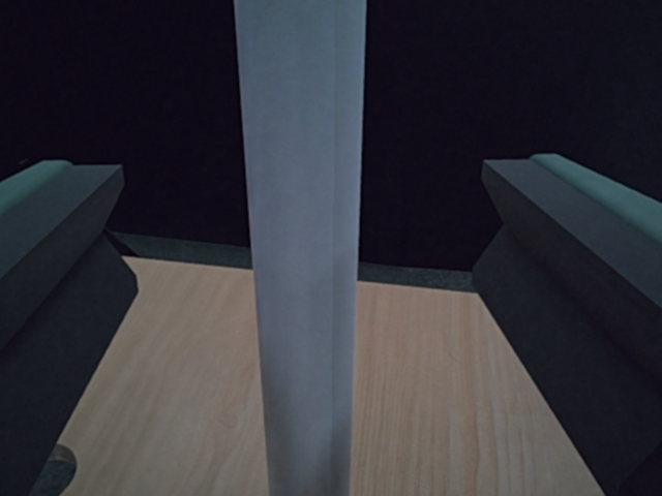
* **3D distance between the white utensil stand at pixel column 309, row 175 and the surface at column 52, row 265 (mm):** 38
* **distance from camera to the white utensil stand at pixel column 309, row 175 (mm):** 89
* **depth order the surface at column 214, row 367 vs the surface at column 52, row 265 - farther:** surface at column 214, row 367
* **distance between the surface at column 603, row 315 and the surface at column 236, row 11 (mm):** 61
